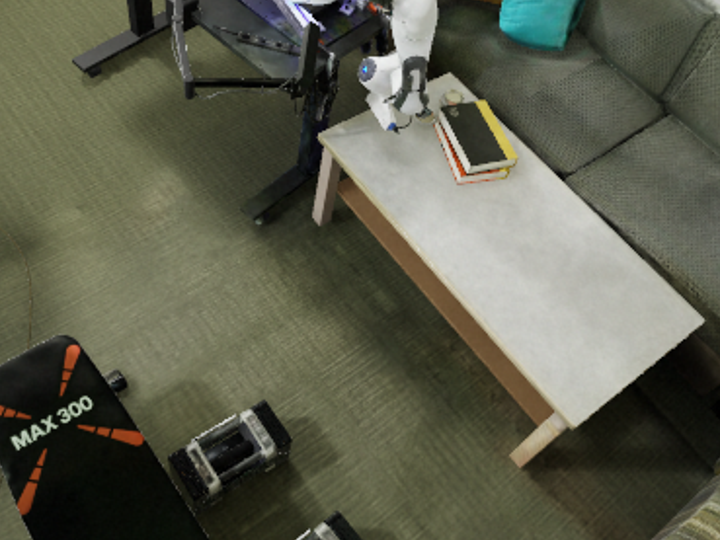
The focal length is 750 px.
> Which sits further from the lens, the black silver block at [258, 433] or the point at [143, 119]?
The point at [143, 119].
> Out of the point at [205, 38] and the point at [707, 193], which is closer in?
The point at [707, 193].
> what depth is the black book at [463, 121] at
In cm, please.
Around 228 cm.
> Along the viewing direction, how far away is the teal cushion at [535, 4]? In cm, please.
Around 254 cm.
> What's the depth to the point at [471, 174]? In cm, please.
Around 223 cm.
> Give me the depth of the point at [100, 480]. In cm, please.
Around 172 cm.
